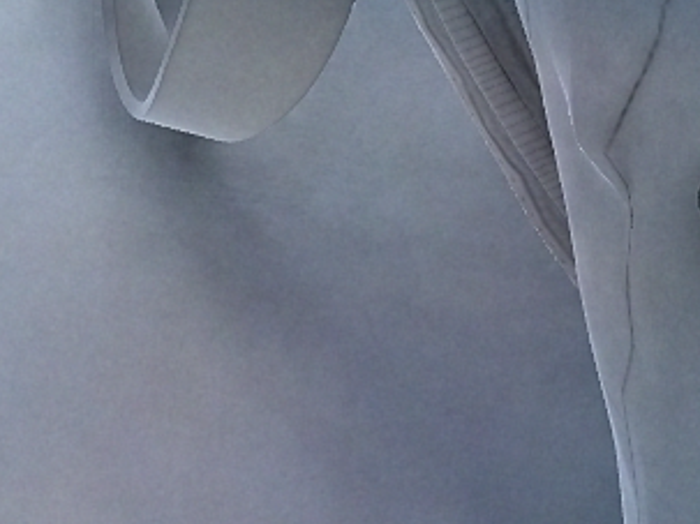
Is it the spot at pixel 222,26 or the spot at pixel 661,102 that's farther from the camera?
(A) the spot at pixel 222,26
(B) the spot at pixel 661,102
A

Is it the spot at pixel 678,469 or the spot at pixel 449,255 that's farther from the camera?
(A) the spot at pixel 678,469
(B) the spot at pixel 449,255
B

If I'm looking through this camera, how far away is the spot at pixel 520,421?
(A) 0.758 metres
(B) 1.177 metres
B

